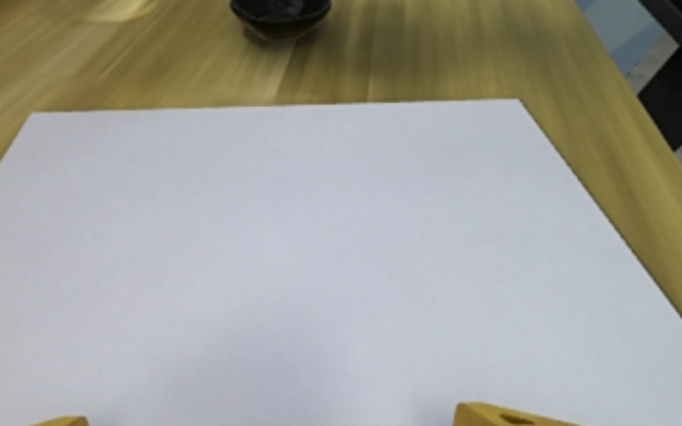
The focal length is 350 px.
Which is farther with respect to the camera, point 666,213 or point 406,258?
point 666,213

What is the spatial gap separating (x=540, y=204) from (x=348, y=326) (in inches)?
4.64

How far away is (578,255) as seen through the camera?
17.4cm

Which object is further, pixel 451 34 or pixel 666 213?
pixel 451 34

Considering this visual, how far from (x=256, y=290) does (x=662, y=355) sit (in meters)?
0.150

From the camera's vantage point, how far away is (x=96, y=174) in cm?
16.8

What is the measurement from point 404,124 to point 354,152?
1.63 inches

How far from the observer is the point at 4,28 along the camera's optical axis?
265mm

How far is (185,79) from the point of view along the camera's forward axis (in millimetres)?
241

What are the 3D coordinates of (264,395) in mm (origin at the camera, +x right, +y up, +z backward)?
(-28, -63, -111)

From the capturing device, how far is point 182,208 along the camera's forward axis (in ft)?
0.527

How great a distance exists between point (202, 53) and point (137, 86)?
6.0cm

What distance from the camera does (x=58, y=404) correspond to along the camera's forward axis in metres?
0.096

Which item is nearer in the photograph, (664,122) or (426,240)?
(426,240)

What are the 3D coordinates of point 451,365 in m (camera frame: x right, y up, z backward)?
(0.037, -0.056, -0.130)

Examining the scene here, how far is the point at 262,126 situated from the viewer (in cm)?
21.1

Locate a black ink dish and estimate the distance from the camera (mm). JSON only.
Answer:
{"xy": [258, 10], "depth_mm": 303}

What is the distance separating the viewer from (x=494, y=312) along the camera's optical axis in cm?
14.8
